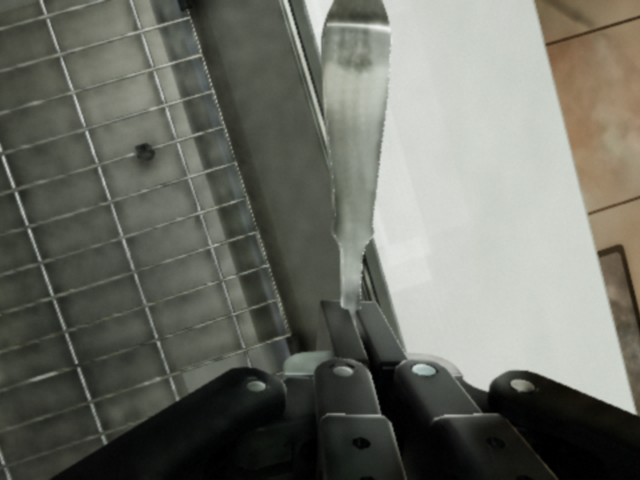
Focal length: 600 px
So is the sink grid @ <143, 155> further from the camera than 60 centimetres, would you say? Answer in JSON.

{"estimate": false}

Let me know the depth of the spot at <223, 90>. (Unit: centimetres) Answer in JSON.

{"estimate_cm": 43.9}

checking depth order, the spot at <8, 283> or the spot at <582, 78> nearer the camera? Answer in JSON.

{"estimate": "spot at <8, 283>"}

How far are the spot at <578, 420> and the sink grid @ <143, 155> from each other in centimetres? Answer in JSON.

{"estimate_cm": 37.2}

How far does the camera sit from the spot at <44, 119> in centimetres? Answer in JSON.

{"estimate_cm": 44.0}

